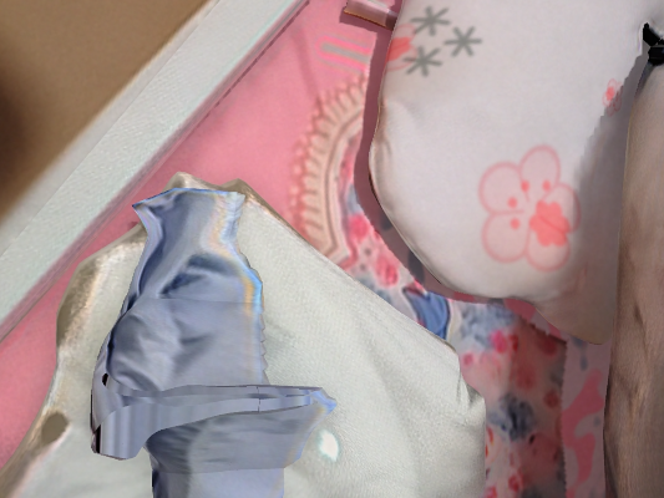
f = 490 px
> Estimate the distance between the camera and the spot at column 597, row 270. Give it in mm. Answer in JSON.
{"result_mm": 287}
> Compute the depth of the light blue cloth at column 175, row 346 in camera coordinates. Give it in mm. Answer in JSON.
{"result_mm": 196}
> Are the camera and the spot at column 599, row 295 less than 200 millimetres apart? Answer in JSON.
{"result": false}
> Which sits in front relative to the camera, the spot at column 290, row 359 or the spot at column 302, row 227? Answer in JSON.
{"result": "spot at column 290, row 359"}
> What's the z-distance of the spot at column 59, row 156 from the camera in mm? Answer in JSON.
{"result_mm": 245}
> Looking at this photo, what's the depth of the spot at column 224, row 248 in mm? Answer in JSON.
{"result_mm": 231}
> What's the distance from my viewpoint to the spot at column 23, row 125 in mm? Answer in JSON.
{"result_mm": 243}
> Determine the distance from the light blue cloth at column 175, row 346 to the spot at column 599, row 295. Give it in mm. Answer in JSON.
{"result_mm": 246}
